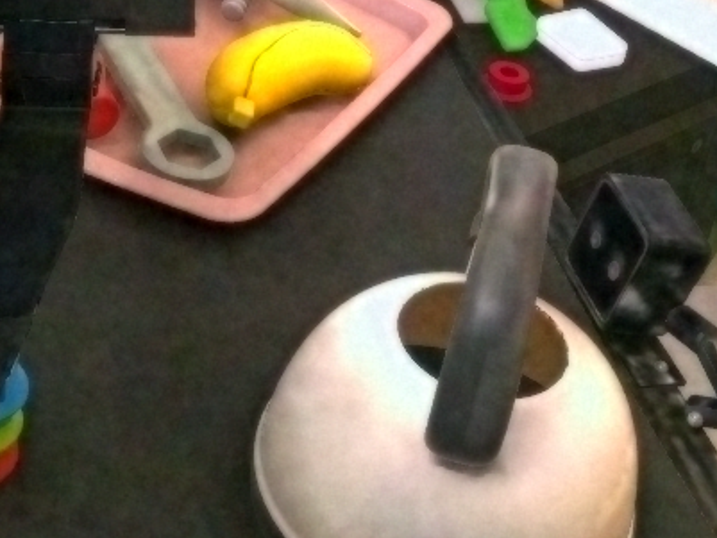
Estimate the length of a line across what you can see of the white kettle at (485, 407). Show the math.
Real size ≈ 11.7 cm
Edge pixels: (250, 478), (613, 370)
Apparent size = √((613 − 250)² + (478 − 370)²) = 379 px
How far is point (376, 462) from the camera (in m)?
0.485
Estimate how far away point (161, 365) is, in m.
0.583
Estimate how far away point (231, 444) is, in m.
0.556
